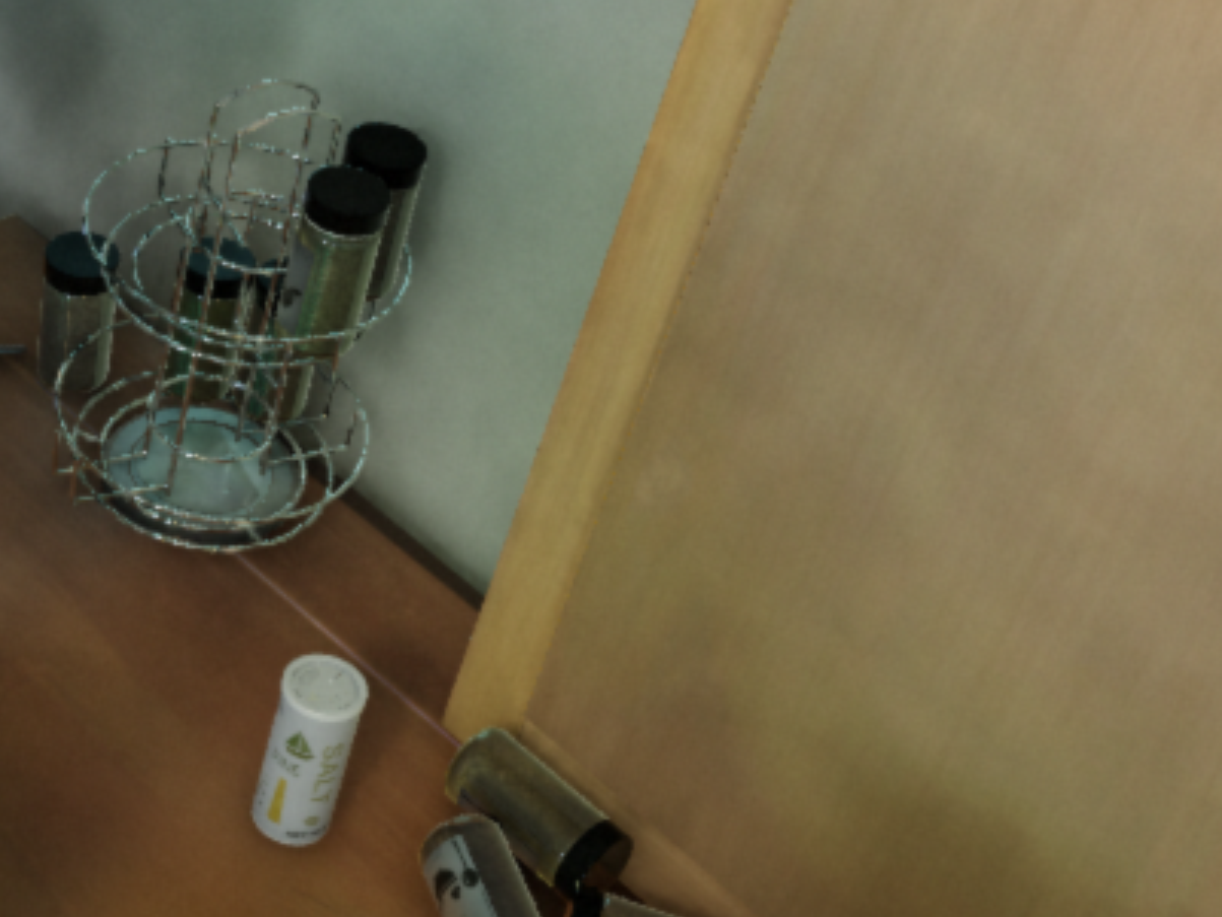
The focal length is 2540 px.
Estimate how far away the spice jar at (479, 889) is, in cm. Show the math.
Real size ≈ 4.2 cm
Endpoints: (439, 908), (520, 871)
Size in the image = √((520 - 439)² + (908 - 871)²) = 89 px
Depth = focal length × real size / size in the image = 2540 × 4.2 / 89 = 119.9 cm
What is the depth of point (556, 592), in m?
1.249
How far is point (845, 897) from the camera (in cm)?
115.6
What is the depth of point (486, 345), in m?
1.397
